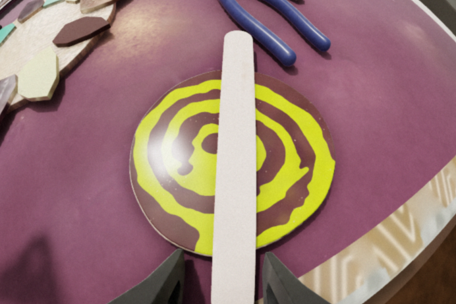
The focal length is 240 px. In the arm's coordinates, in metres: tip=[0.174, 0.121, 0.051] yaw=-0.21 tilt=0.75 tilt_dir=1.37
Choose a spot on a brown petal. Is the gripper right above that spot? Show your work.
Brown petal: at (69, 34)
Where the gripper would land: (224, 260)
Error right in the image ≈ -0.140 m
Error up in the image ≈ 0.167 m
Image right, in the arm's axes = (cos(yaw), sin(yaw)) = (cos(-0.21), sin(-0.21)) = (0.978, -0.208)
Image up, in the arm's axes = (-sin(yaw), cos(yaw)) = (0.208, 0.978)
Move = error right × image right + error up × image up = -0.140 × (0.978, -0.208) + 0.167 × (0.208, 0.978) = (-0.102, 0.192) m
Goal = tip + move = (0.174, 0.121) + (-0.102, 0.192) = (0.072, 0.313) m
Distance to move = √((-0.102)² + 0.192²) = 0.217 m
Lined up (within 0.02 m)? 0.217 ≥ 0.02, so no
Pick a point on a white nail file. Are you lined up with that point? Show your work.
White nail file: at (238, 72)
Where the gripper would land: (224, 260)
Error right in the image ≈ 0.006 m
Error up in the image ≈ 0.106 m
Image right, in the arm's axes = (cos(yaw), sin(yaw)) = (cos(-0.21), sin(-0.21)) = (0.978, -0.208)
Image up, in the arm's axes = (-sin(yaw), cos(yaw)) = (0.208, 0.978)
Move = error right × image right + error up × image up = 0.006 × (0.978, -0.208) + 0.106 × (0.208, 0.978) = (0.028, 0.102) m
Goal = tip + move = (0.174, 0.121) + (0.028, 0.102) = (0.202, 0.223) m
Distance to move = √(0.028² + 0.102²) = 0.106 m
Lined up (within 0.02 m)? 0.106 ≥ 0.02, so no
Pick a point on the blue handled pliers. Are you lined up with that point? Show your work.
Blue handled pliers: at (275, 43)
Where the gripper would land: (224, 260)
Error right in the image ≈ 0.030 m
Error up in the image ≈ 0.135 m
Image right, in the arm's axes = (cos(yaw), sin(yaw)) = (cos(-0.21), sin(-0.21)) = (0.978, -0.208)
Image up, in the arm's axes = (-sin(yaw), cos(yaw)) = (0.208, 0.978)
Move = error right × image right + error up × image up = 0.030 × (0.978, -0.208) + 0.135 × (0.208, 0.978) = (0.057, 0.126) m
Goal = tip + move = (0.174, 0.121) + (0.057, 0.126) = (0.231, 0.247) m
Distance to move = √(0.057² + 0.126²) = 0.138 m
Lined up (within 0.02 m)? 0.138 ≥ 0.02, so no
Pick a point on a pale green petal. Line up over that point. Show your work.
Pale green petal: at (43, 77)
Where the gripper would land: (224, 260)
Error right in the image ≈ -0.144 m
Error up in the image ≈ 0.118 m
Image right, in the arm's axes = (cos(yaw), sin(yaw)) = (cos(-0.21), sin(-0.21)) = (0.978, -0.208)
Image up, in the arm's axes = (-sin(yaw), cos(yaw)) = (0.208, 0.978)
Move = error right × image right + error up × image up = -0.144 × (0.978, -0.208) + 0.118 × (0.208, 0.978) = (-0.116, 0.145) m
Goal = tip + move = (0.174, 0.121) + (-0.116, 0.145) = (0.058, 0.266) m
Distance to move = √((-0.116)² + 0.145²) = 0.186 m
Already lined up (within 0.02 m)? 0.186 ≥ 0.02, so no
